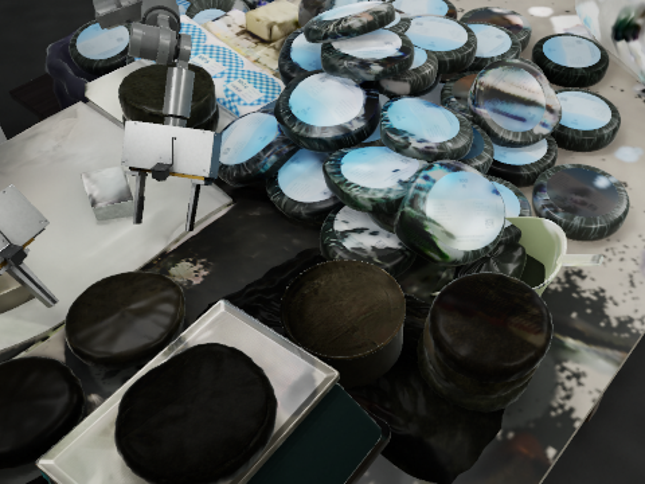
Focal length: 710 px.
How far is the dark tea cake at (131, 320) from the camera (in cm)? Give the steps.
True size ≈ 19.0 cm
Edge pixels: (65, 320), (183, 320)
Apparent size = 183 - 65 = 118 px
Distance = focal length × true size / apparent size = 710 × 19.0 / 118 = 114.3 cm
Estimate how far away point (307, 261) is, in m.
1.361
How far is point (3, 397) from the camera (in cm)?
109.4
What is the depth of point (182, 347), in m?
1.033
